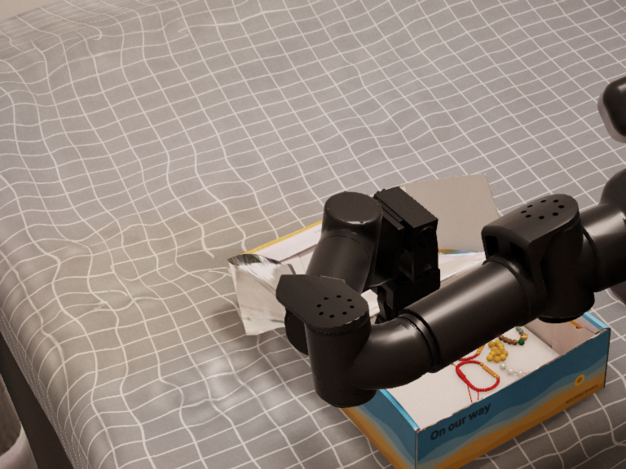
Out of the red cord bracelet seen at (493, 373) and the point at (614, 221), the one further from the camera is the red cord bracelet seen at (493, 373).
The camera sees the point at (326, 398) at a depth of 2.11 metres.
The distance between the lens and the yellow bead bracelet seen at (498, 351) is 2.81 metres.
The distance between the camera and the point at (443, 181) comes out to 2.94 metres.
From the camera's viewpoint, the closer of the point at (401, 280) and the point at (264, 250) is the point at (401, 280).
